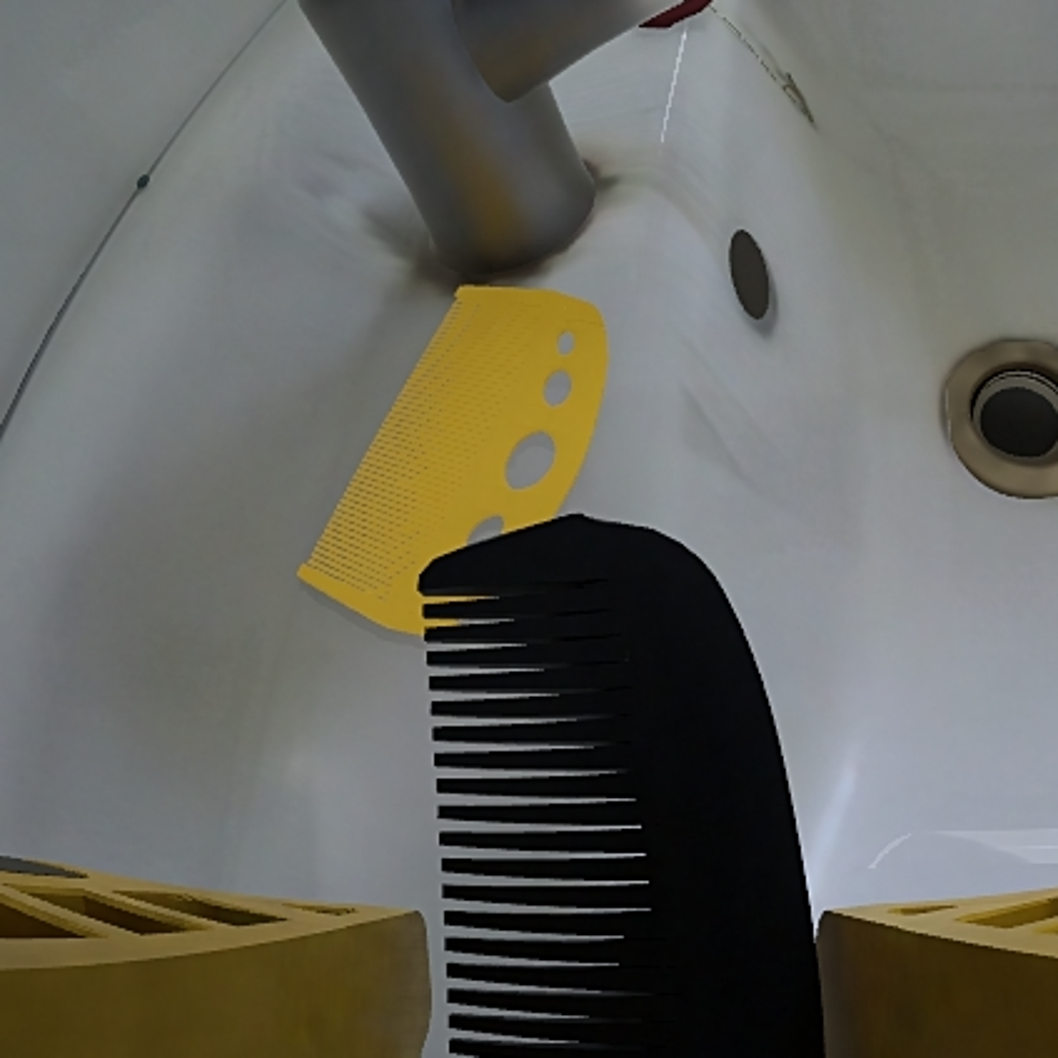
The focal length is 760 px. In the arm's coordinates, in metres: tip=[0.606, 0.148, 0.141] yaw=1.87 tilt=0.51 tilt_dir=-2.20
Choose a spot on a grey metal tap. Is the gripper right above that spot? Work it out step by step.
Grey metal tap: pixel (452, 128)
Going straight down, the gripper lands at: (766, 898)
Error right in the image ≈ -0.040 m
Error up in the image ≈ 0.155 m
Image right, in the arm's axes = (cos(yaw), sin(yaw)) = (cos(1.87), sin(1.87)) = (-0.295, 0.956)
Image up, in the arm's axes = (-sin(yaw), cos(yaw)) = (-0.956, -0.295)
Move = error right · image right + error up · image up = -0.040 · (-0.295, 0.956) + 0.155 · (-0.956, -0.295) = (-0.136, -0.084) m
Goal = tip + move = (0.606, 0.148) + (-0.136, -0.084) = (0.470, 0.064) m
Length of the move = √((-0.136)² + (-0.084)²) = 0.160 m
Lined up (within 0.02 m)? 0.160 ≥ 0.02, so no
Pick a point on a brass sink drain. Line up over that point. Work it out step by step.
Brass sink drain: pixel (994, 472)
Going straight down, the gripper lands at: (766, 898)
Error right in the image ≈ 0.084 m
Error up in the image ≈ 0.131 m
Image right, in the arm's axes = (cos(yaw), sin(yaw)) = (cos(1.87), sin(1.87)) = (-0.295, 0.956)
Image up, in the arm's axes = (-sin(yaw), cos(yaw)) = (-0.956, -0.295)
Move = error right · image right + error up · image up = 0.084 · (-0.295, 0.956) + 0.131 · (-0.956, -0.295) = (-0.150, 0.042) m
Goal = tip + move = (0.606, 0.148) + (-0.150, 0.042) = (0.456, 0.190) m
Length of the move = √((-0.150)² + 0.042²) = 0.156 m
Lined up before moving (within 0.02 m)? 0.156 ≥ 0.02, so no
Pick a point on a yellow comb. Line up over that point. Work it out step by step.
Yellow comb: pixel (485, 375)
Going straight down, the gripper lands at: (766, 898)
Error right in the image ≈ -0.048 m
Error up in the image ≈ 0.116 m
Image right, in the arm's axes = (cos(yaw), sin(yaw)) = (cos(1.87), sin(1.87)) = (-0.295, 0.956)
Image up, in the arm's axes = (-sin(yaw), cos(yaw)) = (-0.956, -0.295)
Move = error right · image right + error up · image up = -0.048 · (-0.295, 0.956) + 0.116 · (-0.956, -0.295) = (-0.097, -0.080) m
Goal = tip + move = (0.606, 0.148) + (-0.097, -0.080) = (0.509, 0.068) m
Length of the move = √((-0.097)² + (-0.080)²) = 0.126 m
Lined up before moving (within 0.02 m)? 0.126 ≥ 0.02, so no
